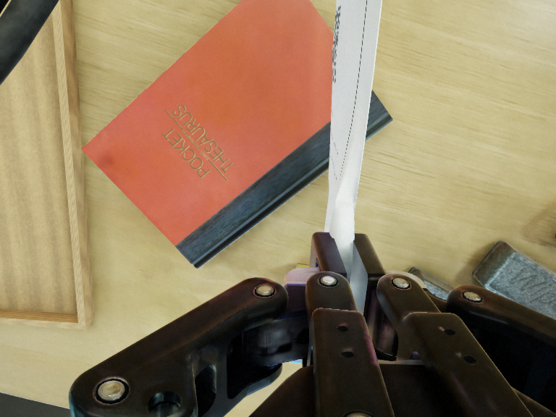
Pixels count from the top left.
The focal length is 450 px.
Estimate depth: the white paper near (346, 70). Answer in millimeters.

198 mm

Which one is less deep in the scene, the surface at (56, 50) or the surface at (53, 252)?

the surface at (56, 50)

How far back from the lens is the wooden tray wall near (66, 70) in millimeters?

406 mm

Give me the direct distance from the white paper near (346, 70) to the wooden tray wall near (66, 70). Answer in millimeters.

312 mm

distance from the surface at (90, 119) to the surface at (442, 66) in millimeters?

347 mm

